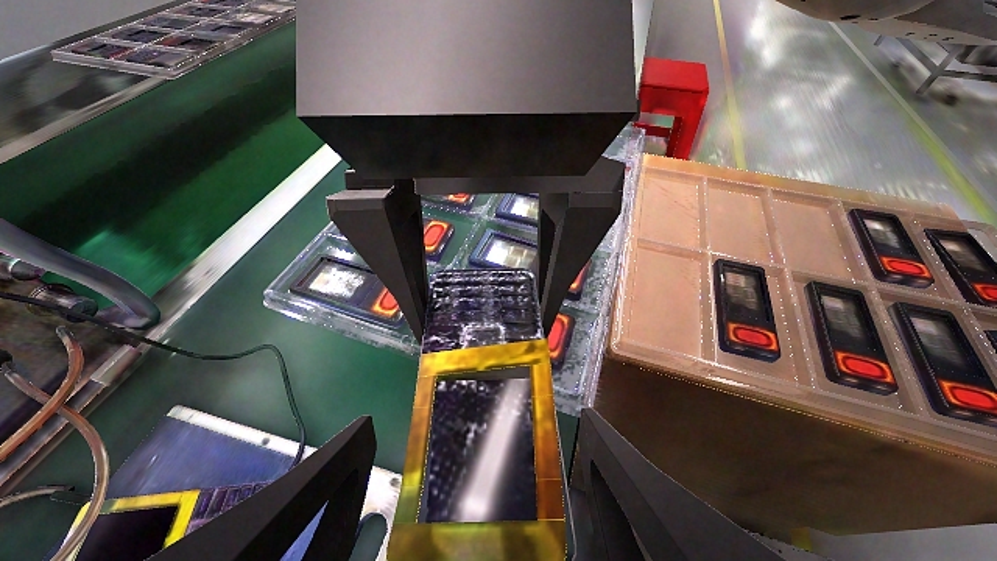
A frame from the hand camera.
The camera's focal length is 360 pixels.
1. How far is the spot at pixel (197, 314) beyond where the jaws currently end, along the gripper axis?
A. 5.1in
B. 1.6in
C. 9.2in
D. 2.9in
C
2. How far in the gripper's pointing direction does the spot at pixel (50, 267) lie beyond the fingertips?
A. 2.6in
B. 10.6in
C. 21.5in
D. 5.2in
D
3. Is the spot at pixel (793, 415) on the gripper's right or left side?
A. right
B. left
A
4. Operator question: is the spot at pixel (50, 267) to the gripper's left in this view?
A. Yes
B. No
A
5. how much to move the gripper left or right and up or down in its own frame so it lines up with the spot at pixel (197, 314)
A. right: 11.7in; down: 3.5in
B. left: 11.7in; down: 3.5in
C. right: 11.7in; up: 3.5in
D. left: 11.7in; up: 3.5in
B
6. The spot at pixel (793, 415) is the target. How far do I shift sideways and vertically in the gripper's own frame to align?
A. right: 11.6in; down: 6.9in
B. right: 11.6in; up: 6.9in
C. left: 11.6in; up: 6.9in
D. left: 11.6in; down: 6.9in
A
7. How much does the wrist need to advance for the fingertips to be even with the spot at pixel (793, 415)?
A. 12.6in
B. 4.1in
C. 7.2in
C
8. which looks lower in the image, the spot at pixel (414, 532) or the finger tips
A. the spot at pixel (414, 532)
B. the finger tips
A
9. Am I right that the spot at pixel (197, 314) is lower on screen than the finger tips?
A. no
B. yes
A
